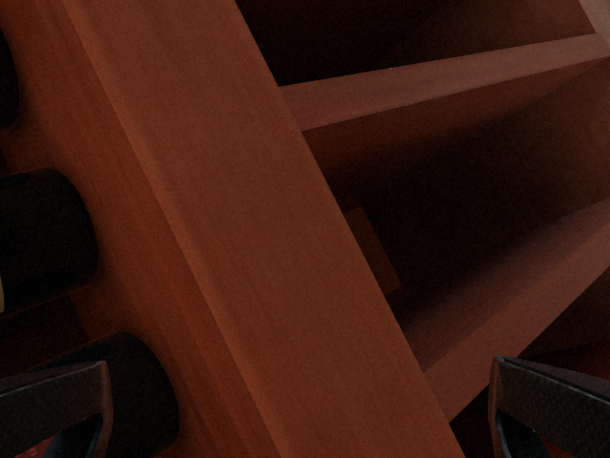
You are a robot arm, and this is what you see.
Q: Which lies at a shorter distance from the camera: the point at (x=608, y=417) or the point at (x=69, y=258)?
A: Weighing the point at (x=608, y=417) against the point at (x=69, y=258) for camera distance, the nearer is the point at (x=608, y=417).
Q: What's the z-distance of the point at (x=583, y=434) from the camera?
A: The point at (x=583, y=434) sits 74 mm from the camera.
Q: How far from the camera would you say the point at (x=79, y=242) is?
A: The distance between the camera and the point at (x=79, y=242) comes out to 312 mm.
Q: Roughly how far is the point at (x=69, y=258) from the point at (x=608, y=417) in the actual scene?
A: The vector from the point at (x=69, y=258) to the point at (x=608, y=417) has a length of 291 mm.
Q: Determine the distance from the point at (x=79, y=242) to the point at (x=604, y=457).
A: As the crow flies, the point at (x=79, y=242) to the point at (x=604, y=457) is 290 mm.
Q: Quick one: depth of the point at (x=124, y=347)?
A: From where the picture was taken, the point at (x=124, y=347) is about 308 mm away.
